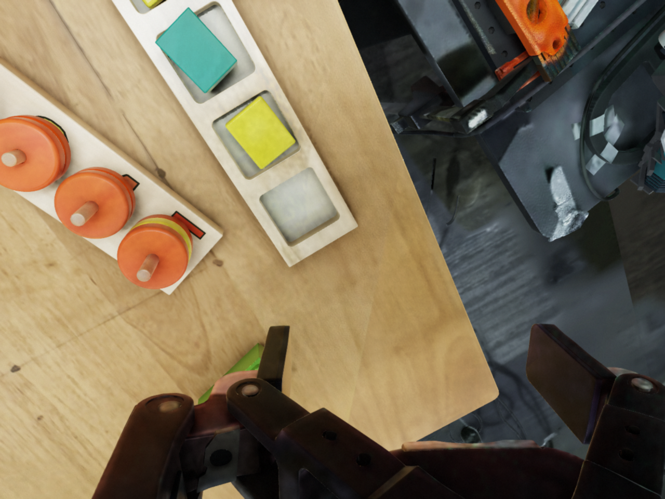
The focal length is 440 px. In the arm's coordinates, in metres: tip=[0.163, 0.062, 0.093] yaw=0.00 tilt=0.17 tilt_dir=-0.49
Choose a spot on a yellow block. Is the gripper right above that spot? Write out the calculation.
Yellow block: pixel (266, 132)
Going straight down, the gripper lands at: (335, 230)
Gap right in the image ~ -0.042 m
Gap up in the image ~ 0.063 m
Image right, in the arm's axes = (cos(yaw), sin(yaw)) = (cos(0.00), sin(0.00)) = (1.000, 0.000)
Image up, in the arm's axes = (-sin(yaw), cos(yaw)) = (0.000, 1.000)
Move = gap right * image right + gap up * image up = -0.042 * (1.000, 0.000) + 0.063 * (0.000, 1.000) = (-0.042, 0.063) m
Target = tip + move = (0.163, 0.062) + (-0.042, 0.063) = (0.121, 0.125) m
Distance to move = sqrt((-0.042)**2 + 0.063**2) = 0.076 m
Lined up (within 0.02 m)? 0.076 >= 0.02, so no
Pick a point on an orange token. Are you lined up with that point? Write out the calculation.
Orange token: pixel (150, 233)
Going straight down, the gripper lands at: (335, 230)
Gap right in the image ~ -0.107 m
Gap up in the image ~ 0.013 m
Image right, in the arm's axes = (cos(yaw), sin(yaw)) = (cos(0.00), sin(0.00)) = (1.000, 0.000)
Image up, in the arm's axes = (-sin(yaw), cos(yaw)) = (0.000, 1.000)
Move = gap right * image right + gap up * image up = -0.107 * (1.000, 0.000) + 0.013 * (0.000, 1.000) = (-0.107, 0.013) m
Target = tip + move = (0.163, 0.062) + (-0.107, 0.013) = (0.056, 0.075) m
Distance to move = sqrt((-0.107)**2 + 0.013**2) = 0.108 m
Lined up (within 0.02 m)? 0.108 >= 0.02, so no
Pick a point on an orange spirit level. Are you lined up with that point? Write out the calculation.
Orange spirit level: pixel (542, 41)
Going straight down, the gripper lands at: (335, 230)
Gap right in the image ~ 0.202 m
Gap up in the image ~ 0.127 m
Image right, in the arm's axes = (cos(yaw), sin(yaw)) = (cos(0.00), sin(0.00)) = (1.000, 0.000)
Image up, in the arm's axes = (-sin(yaw), cos(yaw)) = (0.000, 1.000)
Move = gap right * image right + gap up * image up = 0.202 * (1.000, 0.000) + 0.127 * (0.000, 1.000) = (0.202, 0.127) m
Target = tip + move = (0.163, 0.062) + (0.202, 0.127) = (0.365, 0.189) m
Distance to move = sqrt(0.202**2 + 0.127**2) = 0.239 m
Lined up (within 0.02 m)? 0.239 >= 0.02, so no
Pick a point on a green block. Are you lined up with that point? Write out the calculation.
Green block: pixel (194, 35)
Going straight down, the gripper lands at: (335, 230)
Gap right in the image ~ -0.076 m
Gap up in the image ~ 0.111 m
Image right, in the arm's axes = (cos(yaw), sin(yaw)) = (cos(0.00), sin(0.00)) = (1.000, 0.000)
Image up, in the arm's axes = (-sin(yaw), cos(yaw)) = (0.000, 1.000)
Move = gap right * image right + gap up * image up = -0.076 * (1.000, 0.000) + 0.111 * (0.000, 1.000) = (-0.076, 0.111) m
Target = tip + move = (0.163, 0.062) + (-0.076, 0.111) = (0.087, 0.173) m
Distance to move = sqrt((-0.076)**2 + 0.111**2) = 0.135 m
Lined up (within 0.02 m)? 0.135 >= 0.02, so no
